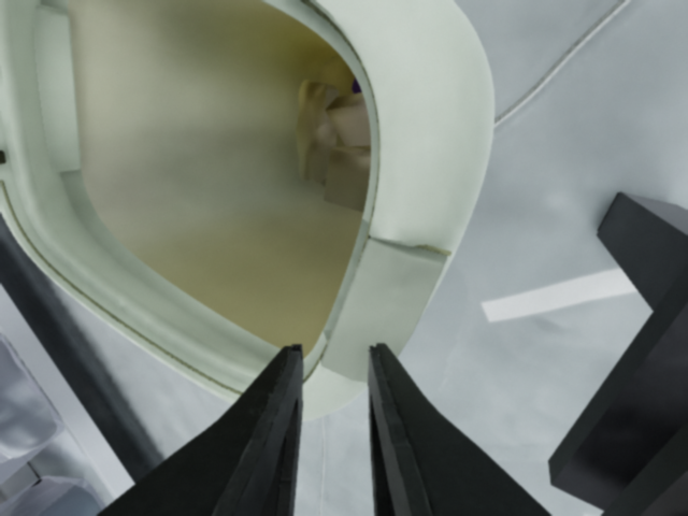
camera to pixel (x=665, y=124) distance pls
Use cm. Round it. 37cm
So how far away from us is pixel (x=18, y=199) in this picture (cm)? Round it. 22cm
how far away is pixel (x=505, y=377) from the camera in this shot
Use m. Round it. 0.55m
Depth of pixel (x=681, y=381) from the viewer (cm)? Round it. 11cm
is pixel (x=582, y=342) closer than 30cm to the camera no
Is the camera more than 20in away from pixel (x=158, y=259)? no
